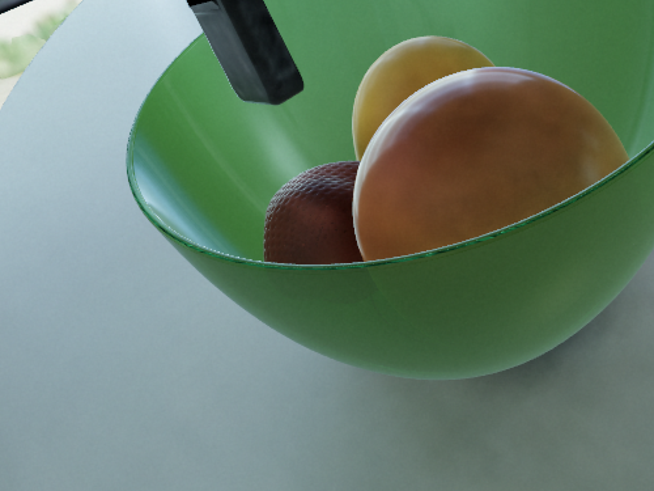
Prompt: Which is nearer in depth, point (3, 202) or point (372, 215)?
Response: point (372, 215)

Prompt: Let me know the depth of point (232, 380). Roughly is fine.
Response: approximately 24 centimetres

Prompt: What's the depth of point (481, 87) in this frame? Roughly is fine.
Response: approximately 17 centimetres

Prompt: So how far is point (481, 87) from point (76, 231)? Roughly is fine.
Response: approximately 23 centimetres

Prompt: Is it the case that point (206, 485) is closer to the camera than point (76, 231)? Write 1 for yes and 0 for no.
Response: 1

Prompt: Measure how far point (3, 202) and point (454, 392) are from each other. Roughly is fine.
Response: approximately 26 centimetres

Prompt: Say how far point (232, 380) is from point (206, 485). Roughly is fine.
Response: approximately 4 centimetres

